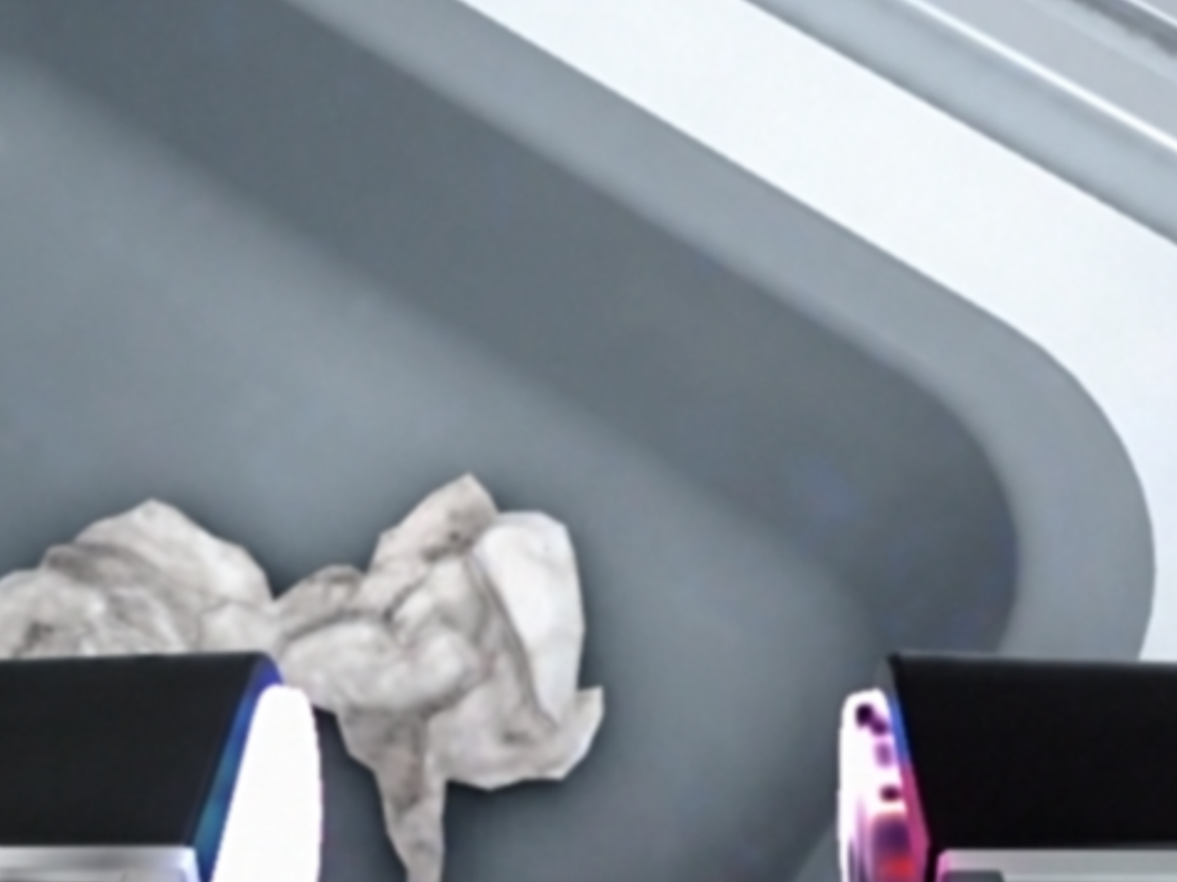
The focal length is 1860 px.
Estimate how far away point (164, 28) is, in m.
0.28
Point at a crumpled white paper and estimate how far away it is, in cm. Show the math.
Location: (472, 665)
Endpoints: (141, 504), (564, 777)
Size in pixels = sqrt((564 - 141)**2 + (777 - 504)**2) = 503 px
Real size ~ 7.4 cm
Depth = focal length * real size / size in pixels = 1860 * 7.4 / 503 = 27.4 cm
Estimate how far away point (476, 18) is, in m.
0.25
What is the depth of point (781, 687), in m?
0.28
